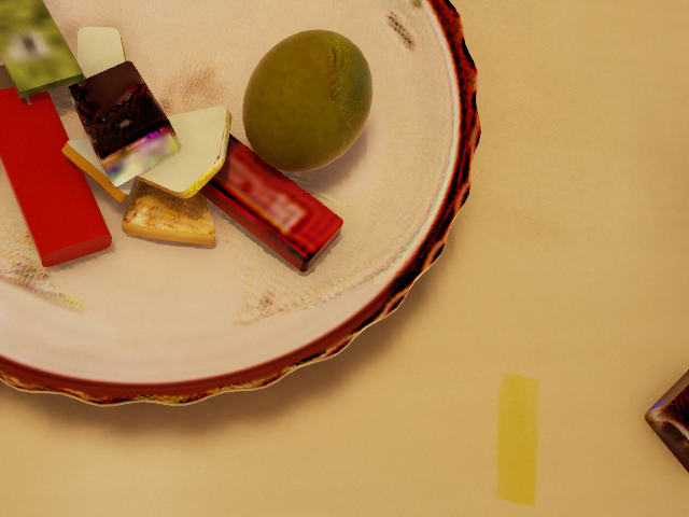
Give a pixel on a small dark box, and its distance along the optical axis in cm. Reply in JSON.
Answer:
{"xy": [137, 119], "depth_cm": 30.7}

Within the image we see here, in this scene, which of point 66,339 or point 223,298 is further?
point 223,298

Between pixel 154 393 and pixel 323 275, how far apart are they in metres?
0.079

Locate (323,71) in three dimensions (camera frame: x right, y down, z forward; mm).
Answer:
(-7, -63, 297)

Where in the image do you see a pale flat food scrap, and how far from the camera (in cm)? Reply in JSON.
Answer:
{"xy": [206, 152], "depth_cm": 30.9}

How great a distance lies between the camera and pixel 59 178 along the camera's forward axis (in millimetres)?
310

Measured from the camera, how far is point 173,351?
299mm

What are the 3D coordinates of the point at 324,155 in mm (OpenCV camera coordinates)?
(-7, -37, 312)

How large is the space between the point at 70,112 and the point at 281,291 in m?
0.108

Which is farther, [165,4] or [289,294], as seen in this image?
[165,4]

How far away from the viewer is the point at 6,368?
27.0 cm

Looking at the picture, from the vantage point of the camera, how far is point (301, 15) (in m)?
0.365

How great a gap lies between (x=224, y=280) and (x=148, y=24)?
0.115 m

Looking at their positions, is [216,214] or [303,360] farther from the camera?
[216,214]

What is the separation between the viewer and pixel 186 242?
1.064 ft

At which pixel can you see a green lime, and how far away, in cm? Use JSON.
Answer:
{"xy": [318, 98], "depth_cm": 29.6}

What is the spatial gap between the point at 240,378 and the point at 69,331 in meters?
0.065

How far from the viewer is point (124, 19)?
1.167 feet

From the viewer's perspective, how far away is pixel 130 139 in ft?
0.987

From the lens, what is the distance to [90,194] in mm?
312
